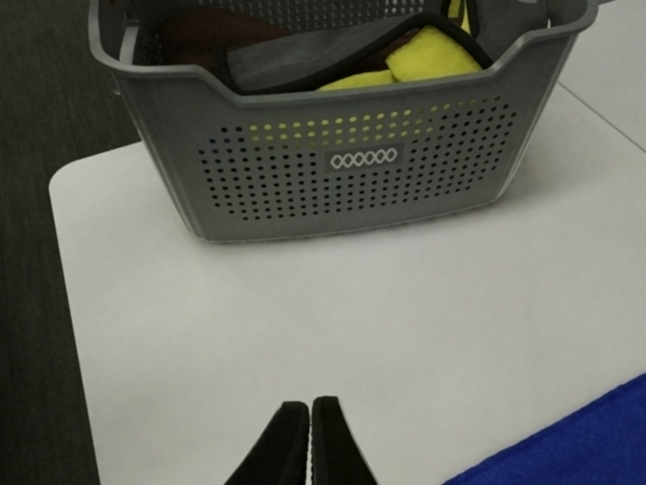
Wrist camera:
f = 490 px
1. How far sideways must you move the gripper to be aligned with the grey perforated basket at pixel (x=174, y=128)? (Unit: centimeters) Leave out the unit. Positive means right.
-10.8
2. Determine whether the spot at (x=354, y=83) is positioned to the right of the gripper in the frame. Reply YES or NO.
YES
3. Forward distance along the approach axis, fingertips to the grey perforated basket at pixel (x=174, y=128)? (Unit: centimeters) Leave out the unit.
24.5
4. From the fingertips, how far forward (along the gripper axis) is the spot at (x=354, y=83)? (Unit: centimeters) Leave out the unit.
31.7
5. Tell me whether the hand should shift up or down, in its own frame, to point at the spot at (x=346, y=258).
down
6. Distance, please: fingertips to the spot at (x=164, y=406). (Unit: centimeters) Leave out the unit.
29.0
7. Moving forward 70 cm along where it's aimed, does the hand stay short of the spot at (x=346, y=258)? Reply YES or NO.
NO
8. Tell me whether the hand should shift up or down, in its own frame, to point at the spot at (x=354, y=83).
up
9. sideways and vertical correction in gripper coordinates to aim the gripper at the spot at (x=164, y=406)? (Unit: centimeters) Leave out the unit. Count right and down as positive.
[-12.4, 14.5]
